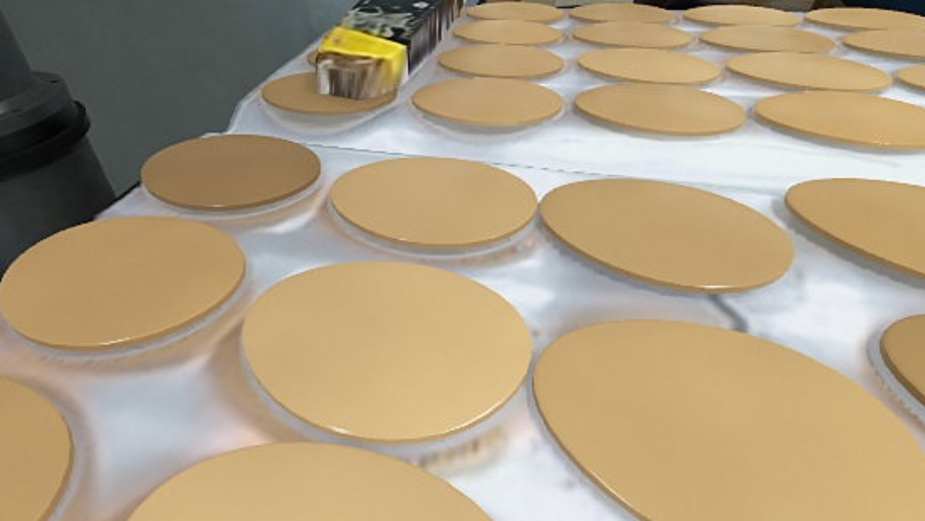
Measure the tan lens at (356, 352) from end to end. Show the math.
Real size ≈ 4.6 cm
Edge pixels: (245, 352), (530, 352)
Size in the image = 530 - 245 = 285 px
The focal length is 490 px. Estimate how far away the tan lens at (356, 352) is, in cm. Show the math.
Distance = focal length · real size / size in the image = 490 · 4.6 / 285 = 7.9 cm
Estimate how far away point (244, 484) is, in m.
0.062
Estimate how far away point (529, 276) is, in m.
0.097
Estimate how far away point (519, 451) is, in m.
0.068
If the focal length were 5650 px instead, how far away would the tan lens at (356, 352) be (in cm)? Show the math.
Distance = focal length · real size / size in the image = 5650 · 4.6 / 285 = 91.2 cm
